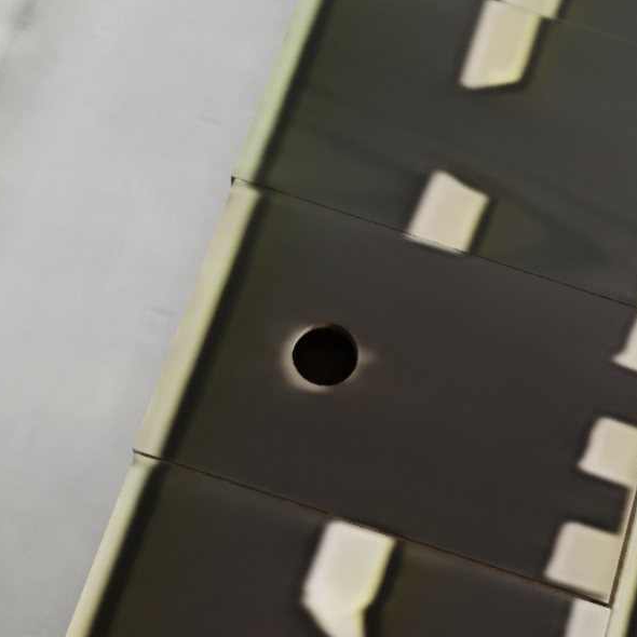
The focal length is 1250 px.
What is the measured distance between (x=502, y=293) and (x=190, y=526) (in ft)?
0.571

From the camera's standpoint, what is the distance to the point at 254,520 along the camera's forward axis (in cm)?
53.3

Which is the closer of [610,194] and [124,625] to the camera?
[124,625]

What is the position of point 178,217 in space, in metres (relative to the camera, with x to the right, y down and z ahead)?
(-0.077, -0.055, 0.692)

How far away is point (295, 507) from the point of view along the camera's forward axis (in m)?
0.535

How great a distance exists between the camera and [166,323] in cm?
67.3

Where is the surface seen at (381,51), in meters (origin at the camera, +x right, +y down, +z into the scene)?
(0.030, -0.129, 0.602)

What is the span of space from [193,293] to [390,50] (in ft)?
0.505

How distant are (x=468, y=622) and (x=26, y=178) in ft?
1.139

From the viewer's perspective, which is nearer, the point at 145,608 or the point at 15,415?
the point at 145,608

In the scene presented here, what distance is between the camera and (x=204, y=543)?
0.529m

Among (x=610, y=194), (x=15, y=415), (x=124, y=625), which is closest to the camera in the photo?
(x=124, y=625)

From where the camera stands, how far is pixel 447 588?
528 mm

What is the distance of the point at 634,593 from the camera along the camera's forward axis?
1.741 feet

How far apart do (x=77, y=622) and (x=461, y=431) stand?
0.594 feet

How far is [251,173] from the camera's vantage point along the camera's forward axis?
0.580 m

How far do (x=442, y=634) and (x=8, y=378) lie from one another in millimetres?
274

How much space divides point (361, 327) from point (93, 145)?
225 millimetres

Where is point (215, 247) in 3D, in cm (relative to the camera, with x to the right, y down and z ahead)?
(-4.6, -3.2, 56.9)

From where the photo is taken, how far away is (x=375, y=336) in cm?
56.0

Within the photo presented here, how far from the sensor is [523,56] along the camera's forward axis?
0.605 metres

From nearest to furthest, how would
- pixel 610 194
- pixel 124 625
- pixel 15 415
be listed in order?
pixel 124 625 → pixel 610 194 → pixel 15 415
